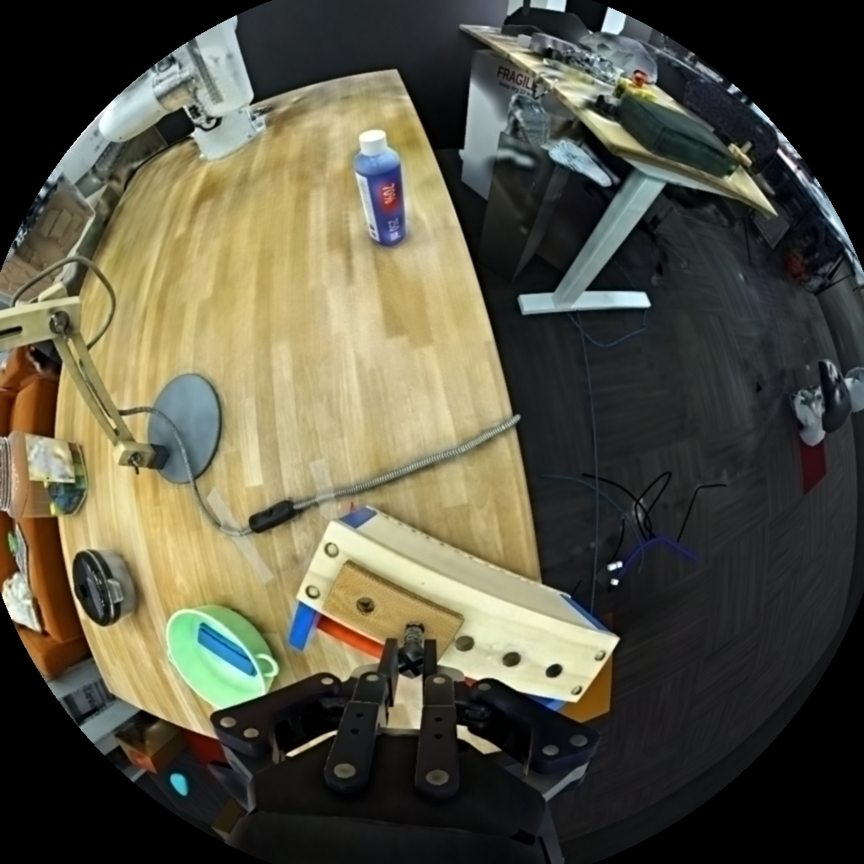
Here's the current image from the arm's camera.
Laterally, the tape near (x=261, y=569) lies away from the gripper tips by 19cm left.
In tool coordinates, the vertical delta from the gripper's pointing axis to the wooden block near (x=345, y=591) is 2cm up.
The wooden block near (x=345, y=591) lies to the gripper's left.
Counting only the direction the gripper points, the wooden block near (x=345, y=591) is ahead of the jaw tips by 4cm.
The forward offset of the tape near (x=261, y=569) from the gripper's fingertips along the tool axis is 17cm.
